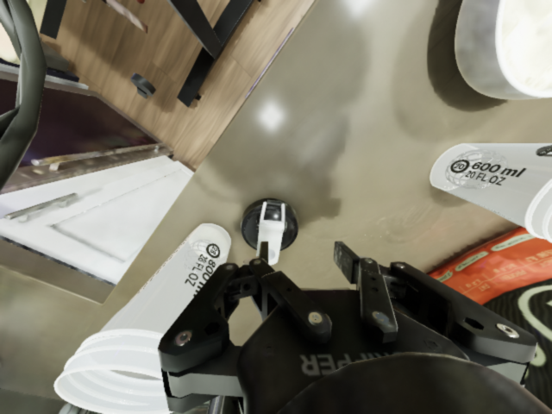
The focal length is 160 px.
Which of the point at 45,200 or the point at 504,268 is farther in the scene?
the point at 45,200

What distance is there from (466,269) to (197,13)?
98.6 centimetres

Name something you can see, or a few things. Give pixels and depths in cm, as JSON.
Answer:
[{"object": "white bowl", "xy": [483, 59], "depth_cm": 14.0}, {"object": "bottle lid", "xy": [278, 228], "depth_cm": 22.2}]

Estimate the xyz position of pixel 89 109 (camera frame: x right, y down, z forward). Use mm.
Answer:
(-907, -476, 777)

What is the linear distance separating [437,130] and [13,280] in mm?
783

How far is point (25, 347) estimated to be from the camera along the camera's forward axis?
414mm

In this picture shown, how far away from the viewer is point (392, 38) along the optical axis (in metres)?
0.177

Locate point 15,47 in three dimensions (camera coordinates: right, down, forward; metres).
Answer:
(-0.112, -0.068, 0.069)

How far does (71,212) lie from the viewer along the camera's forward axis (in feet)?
1.417

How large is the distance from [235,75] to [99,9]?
69.0cm

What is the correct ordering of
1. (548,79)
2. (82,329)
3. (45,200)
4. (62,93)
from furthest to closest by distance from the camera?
(62,93), (45,200), (82,329), (548,79)

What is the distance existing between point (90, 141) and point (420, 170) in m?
1.078

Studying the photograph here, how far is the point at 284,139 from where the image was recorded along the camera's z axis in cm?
21.8

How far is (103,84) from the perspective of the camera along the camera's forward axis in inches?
36.32

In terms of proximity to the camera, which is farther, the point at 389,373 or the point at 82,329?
the point at 82,329

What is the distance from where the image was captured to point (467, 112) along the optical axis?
21.0 centimetres

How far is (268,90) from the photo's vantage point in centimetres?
19.4

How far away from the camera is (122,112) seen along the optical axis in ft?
3.111
